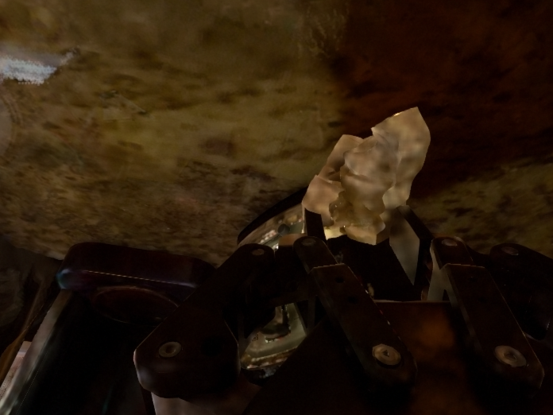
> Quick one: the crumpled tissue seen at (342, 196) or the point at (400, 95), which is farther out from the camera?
point at (400, 95)
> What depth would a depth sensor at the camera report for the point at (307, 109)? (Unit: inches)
11.0
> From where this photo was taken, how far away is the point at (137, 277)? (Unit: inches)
16.5
